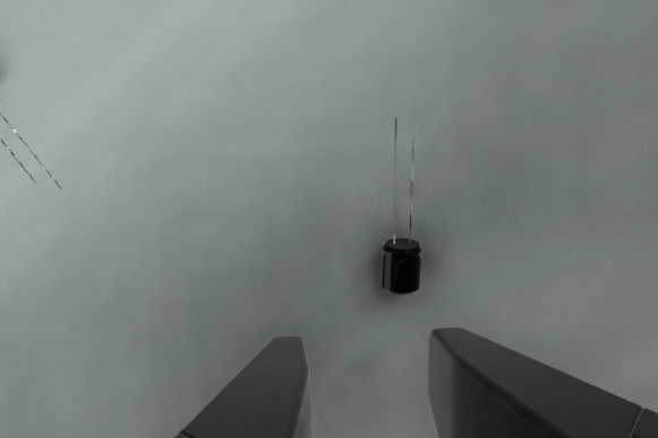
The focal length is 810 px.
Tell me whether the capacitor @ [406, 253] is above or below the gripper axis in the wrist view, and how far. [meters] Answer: 0.009 m up
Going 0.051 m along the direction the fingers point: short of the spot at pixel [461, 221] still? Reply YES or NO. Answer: NO
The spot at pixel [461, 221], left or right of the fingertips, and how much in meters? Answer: 0.019 m right
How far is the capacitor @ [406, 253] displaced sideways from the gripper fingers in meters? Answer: 0.009 m right
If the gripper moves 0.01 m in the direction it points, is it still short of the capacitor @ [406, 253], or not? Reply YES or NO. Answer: YES
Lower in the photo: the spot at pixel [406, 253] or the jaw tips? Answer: the jaw tips
